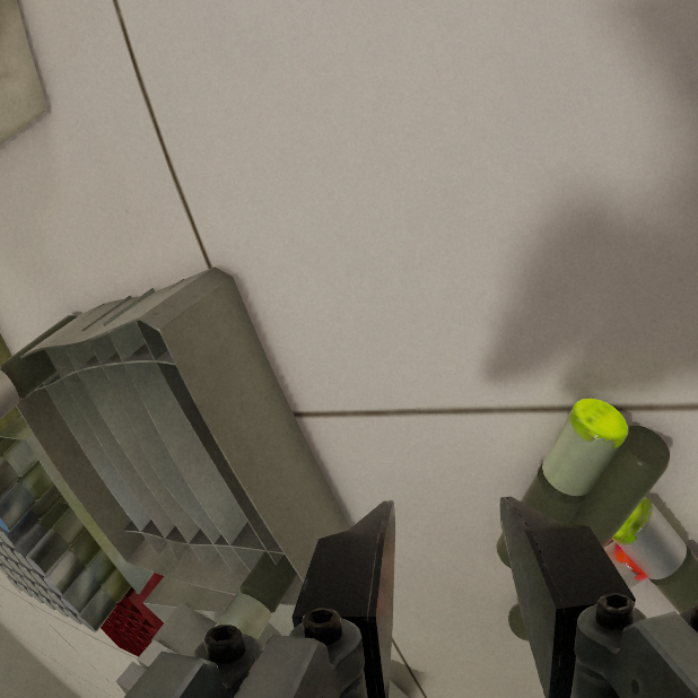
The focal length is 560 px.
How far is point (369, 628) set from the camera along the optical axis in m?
0.074

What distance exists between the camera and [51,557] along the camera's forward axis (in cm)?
32.4

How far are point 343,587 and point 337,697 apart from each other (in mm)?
22

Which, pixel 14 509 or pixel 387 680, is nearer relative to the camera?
pixel 387 680

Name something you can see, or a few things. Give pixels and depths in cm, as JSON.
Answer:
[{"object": "grey grid organizer tray", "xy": [169, 378], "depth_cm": 20.9}, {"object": "vial", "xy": [589, 429], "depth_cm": 15.4}]

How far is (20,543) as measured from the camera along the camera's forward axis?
0.333 metres

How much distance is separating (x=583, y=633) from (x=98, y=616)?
39.0 centimetres

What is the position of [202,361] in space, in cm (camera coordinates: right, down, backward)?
(-5.1, 0.4, -19.1)

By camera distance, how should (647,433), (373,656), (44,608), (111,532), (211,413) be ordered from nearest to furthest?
1. (373,656)
2. (647,433)
3. (211,413)
4. (111,532)
5. (44,608)

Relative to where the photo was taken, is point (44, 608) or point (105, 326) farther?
point (44, 608)

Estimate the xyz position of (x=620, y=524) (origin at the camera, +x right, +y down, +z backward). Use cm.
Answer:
(9.1, 5.9, -16.7)

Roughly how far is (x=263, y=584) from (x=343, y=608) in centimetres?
18.0

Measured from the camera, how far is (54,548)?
32.8cm

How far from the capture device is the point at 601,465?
0.159 m

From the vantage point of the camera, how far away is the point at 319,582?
8.4cm

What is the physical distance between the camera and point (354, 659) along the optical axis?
0.065 metres

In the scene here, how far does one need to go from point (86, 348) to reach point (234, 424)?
9.3 centimetres

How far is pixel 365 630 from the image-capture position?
0.243 ft
